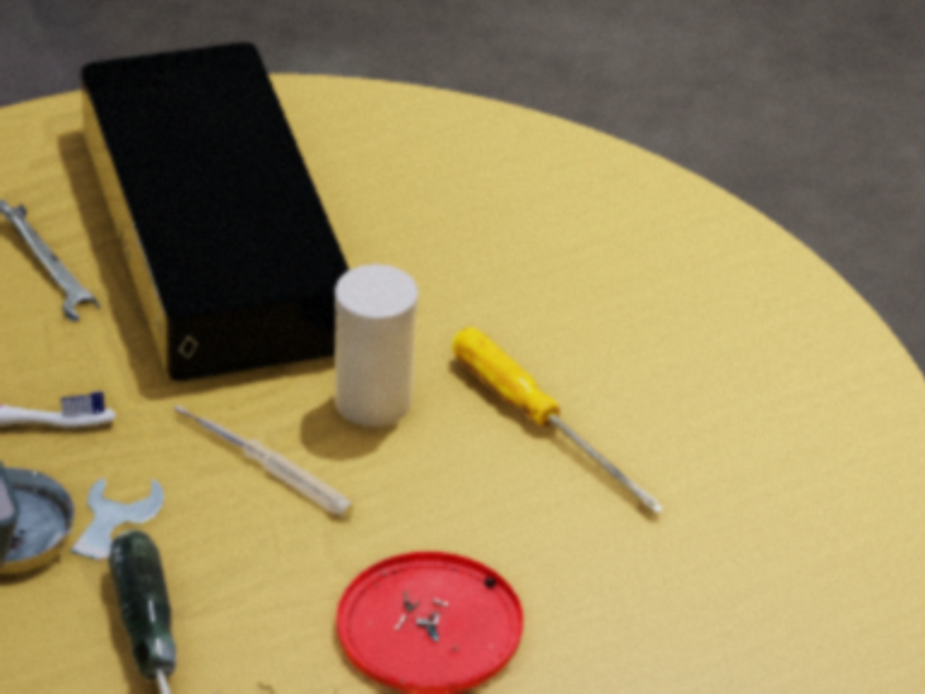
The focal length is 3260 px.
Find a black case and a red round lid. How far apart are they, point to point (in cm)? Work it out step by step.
Black case: pixel (172, 174), depth ≈ 234.4 cm
Red round lid: pixel (487, 651), depth ≈ 210.1 cm
Gap across the image ≈ 39.9 cm
Depth gap = 234.4 - 210.1 = 24.3 cm
Total distance = √(gap across the image² + depth gap²) = √(39.9² + 24.3²) = 46.7 cm
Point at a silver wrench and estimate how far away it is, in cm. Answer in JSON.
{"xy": [13, 213], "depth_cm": 236.9}
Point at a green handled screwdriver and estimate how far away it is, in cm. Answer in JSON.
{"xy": [152, 644], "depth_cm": 204.4}
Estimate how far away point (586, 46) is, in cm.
388.4
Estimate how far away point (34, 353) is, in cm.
227.8
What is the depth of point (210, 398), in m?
2.26
